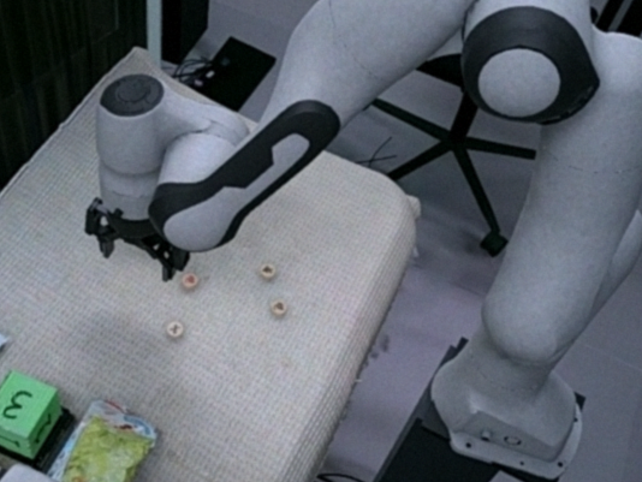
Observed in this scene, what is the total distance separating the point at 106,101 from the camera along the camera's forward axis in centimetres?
93.3

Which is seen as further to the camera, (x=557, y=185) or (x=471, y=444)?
(x=471, y=444)

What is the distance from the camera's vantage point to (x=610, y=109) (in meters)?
0.79

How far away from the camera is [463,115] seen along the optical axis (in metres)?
2.38

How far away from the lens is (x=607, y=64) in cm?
78.3

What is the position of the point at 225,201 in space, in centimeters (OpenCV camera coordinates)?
(-10.1, -4.2, 89.7)

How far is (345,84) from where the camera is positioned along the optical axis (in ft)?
2.71

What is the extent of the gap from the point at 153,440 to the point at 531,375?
1.606ft

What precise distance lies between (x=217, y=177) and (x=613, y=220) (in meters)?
0.41

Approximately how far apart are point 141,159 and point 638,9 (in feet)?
4.12

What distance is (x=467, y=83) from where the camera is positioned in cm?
75.3

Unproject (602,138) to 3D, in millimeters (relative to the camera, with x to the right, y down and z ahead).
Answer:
(262, -95, 809)

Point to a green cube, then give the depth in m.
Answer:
(11, 412), 1.024 m

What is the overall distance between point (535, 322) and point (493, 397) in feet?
0.88

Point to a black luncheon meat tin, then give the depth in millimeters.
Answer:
[49, 451], 1082 millimeters

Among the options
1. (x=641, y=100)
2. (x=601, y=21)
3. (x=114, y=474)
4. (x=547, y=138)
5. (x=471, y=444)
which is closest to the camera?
(x=641, y=100)

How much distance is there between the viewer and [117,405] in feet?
3.80

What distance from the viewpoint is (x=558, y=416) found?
1.18 metres

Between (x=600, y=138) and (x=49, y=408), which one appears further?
(x=49, y=408)
